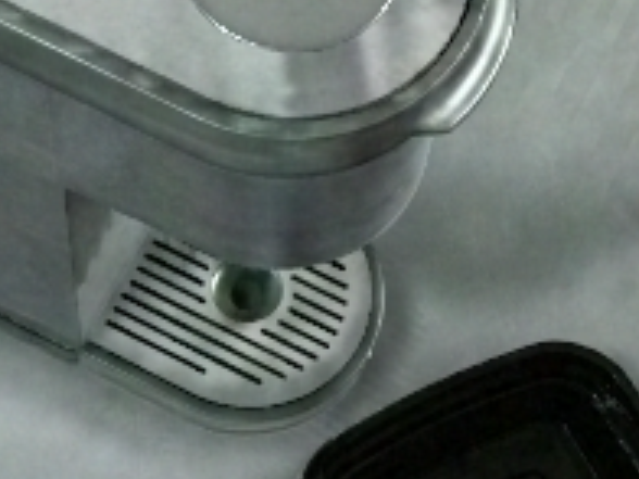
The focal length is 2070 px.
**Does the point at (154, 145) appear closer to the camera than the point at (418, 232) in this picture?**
Yes

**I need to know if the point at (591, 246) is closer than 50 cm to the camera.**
No

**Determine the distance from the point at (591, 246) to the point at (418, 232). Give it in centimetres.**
About 7.3 cm

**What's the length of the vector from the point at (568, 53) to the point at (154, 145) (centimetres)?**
About 35.8 cm

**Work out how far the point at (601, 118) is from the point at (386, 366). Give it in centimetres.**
About 14.8 cm

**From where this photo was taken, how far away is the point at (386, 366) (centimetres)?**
About 85.7 cm

